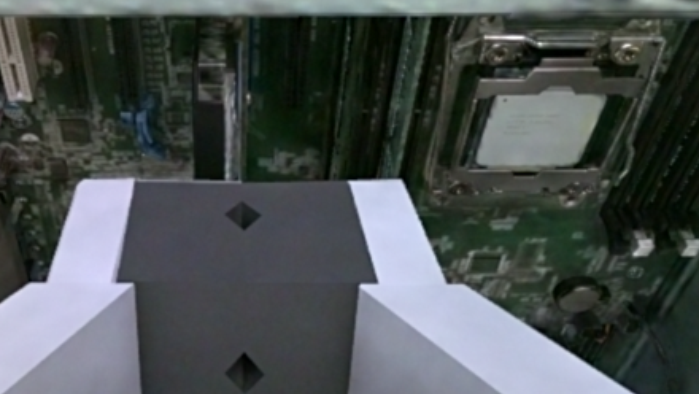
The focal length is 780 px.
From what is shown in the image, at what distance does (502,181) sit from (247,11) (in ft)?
0.826

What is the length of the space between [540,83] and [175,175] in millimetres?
148

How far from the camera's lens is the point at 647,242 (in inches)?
14.08

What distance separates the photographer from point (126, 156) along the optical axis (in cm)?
31.3

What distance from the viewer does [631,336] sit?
17.46 inches

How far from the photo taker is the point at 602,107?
12.20 inches

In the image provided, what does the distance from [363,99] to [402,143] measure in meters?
0.030

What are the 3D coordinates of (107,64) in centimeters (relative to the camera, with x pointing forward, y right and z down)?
(27.8, -9.0, -4.9)

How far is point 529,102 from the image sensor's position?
304 mm

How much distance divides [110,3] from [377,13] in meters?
0.034

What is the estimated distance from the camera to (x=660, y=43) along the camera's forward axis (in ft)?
0.962

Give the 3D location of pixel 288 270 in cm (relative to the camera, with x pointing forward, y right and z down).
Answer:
(5.8, -0.5, 0.5)

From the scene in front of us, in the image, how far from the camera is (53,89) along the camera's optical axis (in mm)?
283

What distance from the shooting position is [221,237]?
0.061 metres
